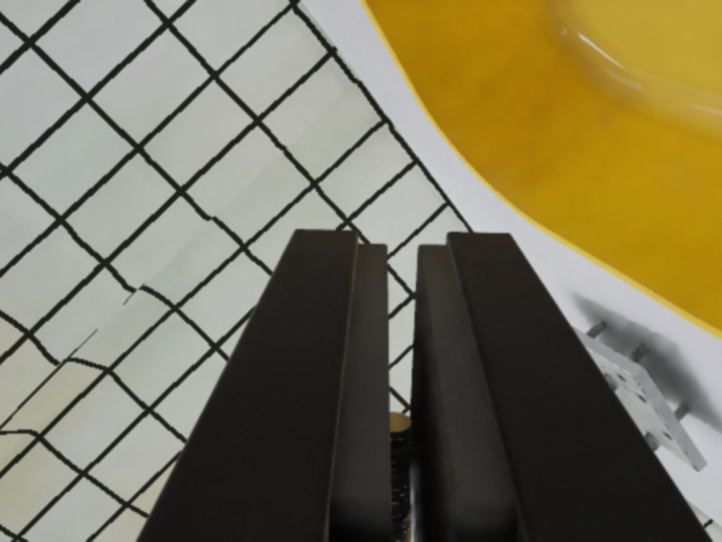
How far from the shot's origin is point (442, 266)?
5.6 centimetres

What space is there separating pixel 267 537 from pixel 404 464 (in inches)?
1.66

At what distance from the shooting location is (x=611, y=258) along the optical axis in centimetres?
19.7

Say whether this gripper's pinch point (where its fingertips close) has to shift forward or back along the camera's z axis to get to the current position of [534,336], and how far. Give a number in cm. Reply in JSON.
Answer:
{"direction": "back", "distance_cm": 2.5}

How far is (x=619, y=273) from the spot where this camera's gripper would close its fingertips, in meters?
0.15

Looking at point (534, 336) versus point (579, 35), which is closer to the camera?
point (534, 336)

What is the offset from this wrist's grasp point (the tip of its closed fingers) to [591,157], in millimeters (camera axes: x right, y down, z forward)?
(80, -51, 152)

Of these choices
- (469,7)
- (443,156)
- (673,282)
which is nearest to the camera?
(673,282)

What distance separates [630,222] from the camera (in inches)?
7.82

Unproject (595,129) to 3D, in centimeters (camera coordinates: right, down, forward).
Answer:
(8.7, -5.2, 22.2)

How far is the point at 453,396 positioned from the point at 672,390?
49.5 cm

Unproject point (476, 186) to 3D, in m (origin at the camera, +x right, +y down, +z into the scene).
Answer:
(0.092, -0.068, 0.482)

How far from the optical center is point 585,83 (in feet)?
0.74

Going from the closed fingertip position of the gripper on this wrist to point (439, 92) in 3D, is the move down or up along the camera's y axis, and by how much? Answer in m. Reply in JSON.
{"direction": "up", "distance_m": 0.076}

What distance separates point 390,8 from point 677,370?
1.126ft

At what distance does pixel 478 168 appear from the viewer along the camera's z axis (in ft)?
0.77

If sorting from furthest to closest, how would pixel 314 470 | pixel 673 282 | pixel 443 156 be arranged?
pixel 443 156 → pixel 673 282 → pixel 314 470

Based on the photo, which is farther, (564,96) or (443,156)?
(443,156)

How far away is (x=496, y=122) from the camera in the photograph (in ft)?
0.76

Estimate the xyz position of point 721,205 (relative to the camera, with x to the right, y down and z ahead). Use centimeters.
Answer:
(11.0, -2.0, 18.2)

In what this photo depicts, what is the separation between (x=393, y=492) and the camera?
68mm

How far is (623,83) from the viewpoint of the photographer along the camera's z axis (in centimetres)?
21.9

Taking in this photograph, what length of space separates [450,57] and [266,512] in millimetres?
214

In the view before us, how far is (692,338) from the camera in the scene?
0.36 meters

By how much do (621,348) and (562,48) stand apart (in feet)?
1.09

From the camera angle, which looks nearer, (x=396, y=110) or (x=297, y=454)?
(x=297, y=454)
